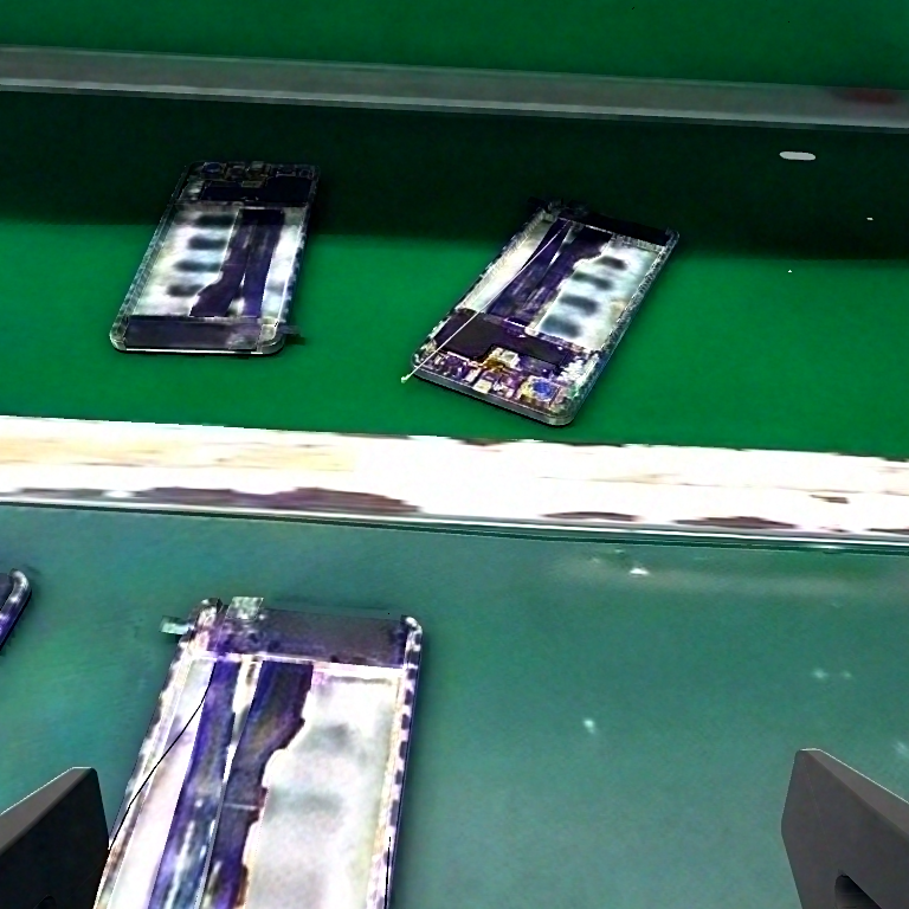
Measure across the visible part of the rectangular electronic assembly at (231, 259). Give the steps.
True size ~ 7.8 cm
Opposite edges: (148, 249), (301, 269)
Size in pixels = sqrt((301 - 148)**2 + (269 - 249)**2) = 154 px
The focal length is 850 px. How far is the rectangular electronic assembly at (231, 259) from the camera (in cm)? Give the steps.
Depth = focal length * true size / size in pixels = 850 * 7.8 / 154 = 43.1 cm
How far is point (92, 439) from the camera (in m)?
0.331
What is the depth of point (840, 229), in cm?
46.5
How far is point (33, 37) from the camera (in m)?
0.607
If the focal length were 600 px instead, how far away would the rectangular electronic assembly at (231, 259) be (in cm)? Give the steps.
Depth = focal length * true size / size in pixels = 600 * 7.8 / 154 = 30.4 cm
